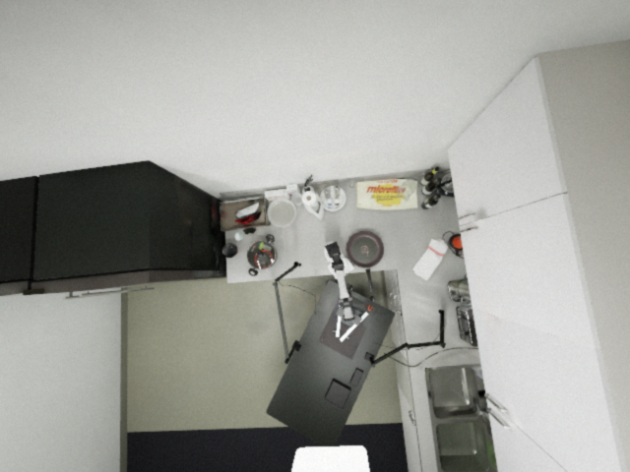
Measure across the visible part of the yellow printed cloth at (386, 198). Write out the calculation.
True span ≈ 26.7 cm
Edge pixels: (385, 180), (387, 210)
Span in the image = √((387 − 385)² + (210 − 180)²) = 30 px
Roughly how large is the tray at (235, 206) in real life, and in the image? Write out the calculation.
True span ≈ 41.2 cm
Edge pixels: (219, 216), (265, 210)
Span in the image = √((265 − 219)² + (216 − 210)²) = 46 px
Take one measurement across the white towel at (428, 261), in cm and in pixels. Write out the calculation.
True span ≈ 36.2 cm
Edge pixels: (419, 276), (442, 240)
Span in the image = √((442 − 419)² + (276 − 240)²) = 43 px
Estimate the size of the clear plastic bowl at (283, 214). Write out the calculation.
True span ≈ 25.9 cm
Edge pixels: (281, 197), (281, 227)
Span in the image = 227 − 197 = 30 px
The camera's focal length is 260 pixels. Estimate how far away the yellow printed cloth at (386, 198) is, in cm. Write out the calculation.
Distance = focal length × true span ÷ span in the image = 260 × 26.7 ÷ 30 = 231.4 cm
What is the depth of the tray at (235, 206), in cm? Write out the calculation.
Distance = focal length × true span ÷ span in the image = 260 × 41.2 ÷ 46 = 232.9 cm
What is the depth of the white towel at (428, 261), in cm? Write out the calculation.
Distance = focal length × true span ÷ span in the image = 260 × 36.2 ÷ 43 = 218.9 cm
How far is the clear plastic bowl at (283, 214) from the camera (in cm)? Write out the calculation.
Distance = focal length × true span ÷ span in the image = 260 × 25.9 ÷ 30 = 224.5 cm
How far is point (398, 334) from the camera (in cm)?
250.6
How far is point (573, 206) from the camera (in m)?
0.888
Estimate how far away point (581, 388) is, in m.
0.896
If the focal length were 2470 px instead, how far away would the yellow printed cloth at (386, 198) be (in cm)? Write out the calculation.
Distance = focal length × true span ÷ span in the image = 2470 × 26.7 ÷ 30 = 2198.3 cm
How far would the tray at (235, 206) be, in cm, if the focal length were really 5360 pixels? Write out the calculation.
Distance = focal length × true span ÷ span in the image = 5360 × 41.2 ÷ 46 = 4800.7 cm
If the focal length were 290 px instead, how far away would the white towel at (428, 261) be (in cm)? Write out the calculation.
Distance = focal length × true span ÷ span in the image = 290 × 36.2 ÷ 43 = 244.1 cm
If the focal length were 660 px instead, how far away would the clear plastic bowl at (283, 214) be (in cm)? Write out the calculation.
Distance = focal length × true span ÷ span in the image = 660 × 25.9 ÷ 30 = 569.8 cm
